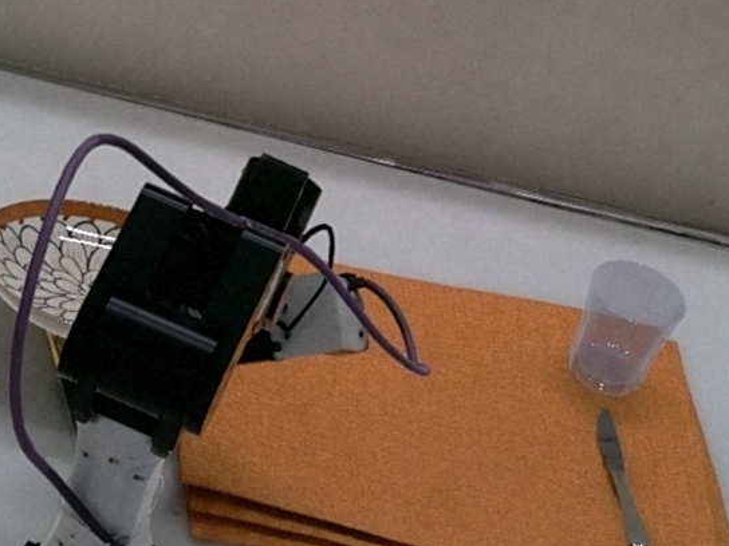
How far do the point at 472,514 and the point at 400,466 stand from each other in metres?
0.071

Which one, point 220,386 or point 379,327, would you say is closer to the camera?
point 220,386

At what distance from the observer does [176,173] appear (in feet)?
7.880

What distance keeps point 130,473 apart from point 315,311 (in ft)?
1.244

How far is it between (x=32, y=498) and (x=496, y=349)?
48.7 cm

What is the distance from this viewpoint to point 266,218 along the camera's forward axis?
185.3 centimetres

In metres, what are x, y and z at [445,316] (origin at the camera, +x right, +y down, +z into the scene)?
(0.069, 0.037, 2.346)

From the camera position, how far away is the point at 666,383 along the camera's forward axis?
2.356 meters

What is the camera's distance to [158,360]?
1536 mm

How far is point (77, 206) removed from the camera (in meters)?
2.191

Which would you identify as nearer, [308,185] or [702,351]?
[308,185]

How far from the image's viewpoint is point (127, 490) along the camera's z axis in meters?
1.626

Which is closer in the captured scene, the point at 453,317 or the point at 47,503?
the point at 47,503

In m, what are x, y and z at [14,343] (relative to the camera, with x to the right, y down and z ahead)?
(-0.193, 0.039, 1.508)

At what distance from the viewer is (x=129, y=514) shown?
1645mm

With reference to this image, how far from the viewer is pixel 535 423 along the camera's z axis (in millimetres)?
2262

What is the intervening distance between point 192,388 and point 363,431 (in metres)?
0.660
